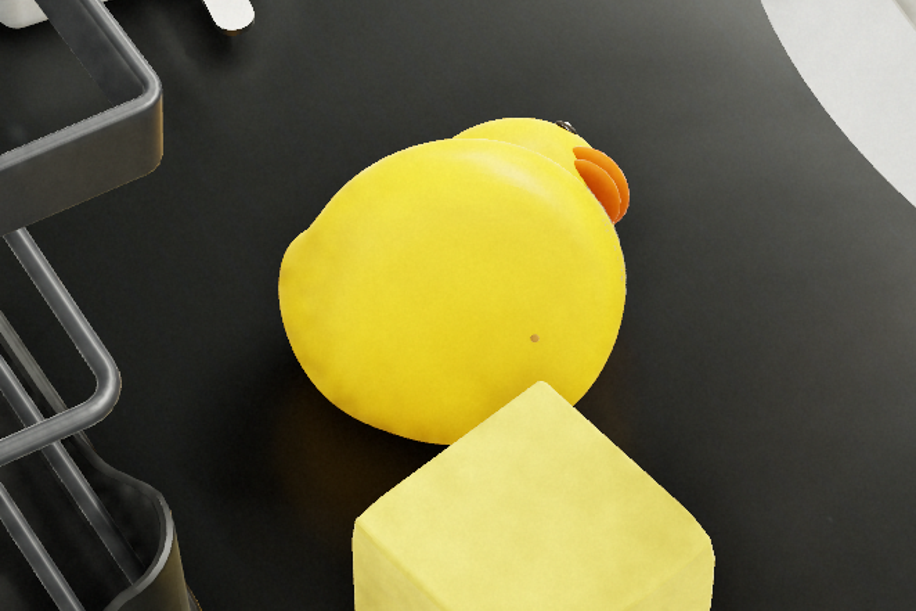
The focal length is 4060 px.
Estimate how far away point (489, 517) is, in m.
0.541
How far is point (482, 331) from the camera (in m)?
0.574
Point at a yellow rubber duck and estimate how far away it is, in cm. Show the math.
Pixel: (523, 219)
Opposite edges: (289, 340), (618, 235)
Span in pixels = √((618 − 289)² + (340 − 235)²) = 345 px
Physical span ≈ 4.9 cm
Distance from the camera = focal length × physical span / span in pixels = 4060 × 4.9 / 345 = 57.7 cm
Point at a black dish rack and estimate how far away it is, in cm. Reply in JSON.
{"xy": [46, 164], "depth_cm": 46.4}
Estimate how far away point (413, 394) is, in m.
0.577
